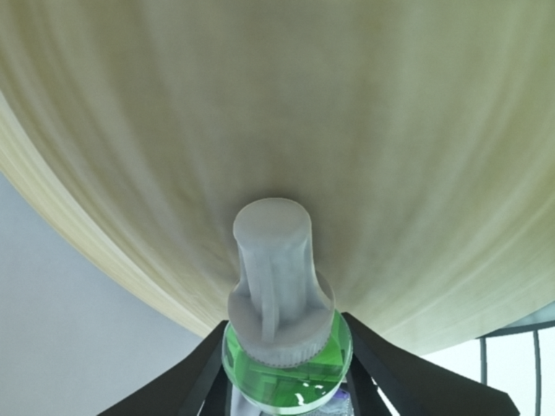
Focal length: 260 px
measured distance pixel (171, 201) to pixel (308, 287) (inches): 1.6
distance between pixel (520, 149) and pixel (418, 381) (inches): 2.1
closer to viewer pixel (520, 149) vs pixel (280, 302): pixel (520, 149)
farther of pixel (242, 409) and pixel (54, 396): pixel (242, 409)
